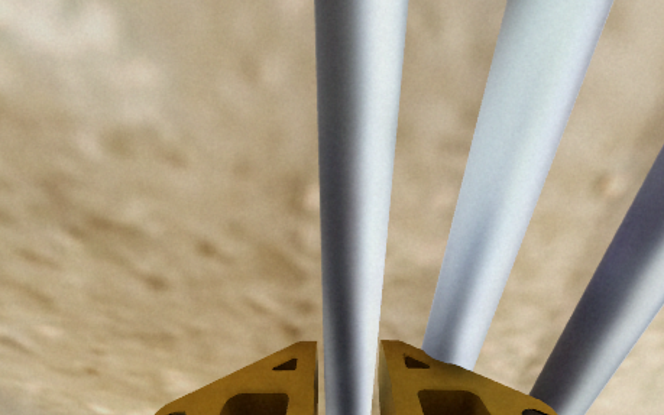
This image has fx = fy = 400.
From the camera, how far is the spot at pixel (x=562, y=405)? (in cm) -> The spot at pixel (x=562, y=405) sits about 9 cm away.
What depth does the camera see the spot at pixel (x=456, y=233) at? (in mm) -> The spot at pixel (x=456, y=233) sits about 65 mm away.
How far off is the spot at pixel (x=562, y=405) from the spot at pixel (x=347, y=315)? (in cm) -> roughly 6 cm
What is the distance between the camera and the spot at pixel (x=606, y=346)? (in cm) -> It's 7 cm away.
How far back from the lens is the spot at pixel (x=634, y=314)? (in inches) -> Maybe 3 in.
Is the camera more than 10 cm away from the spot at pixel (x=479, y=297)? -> no
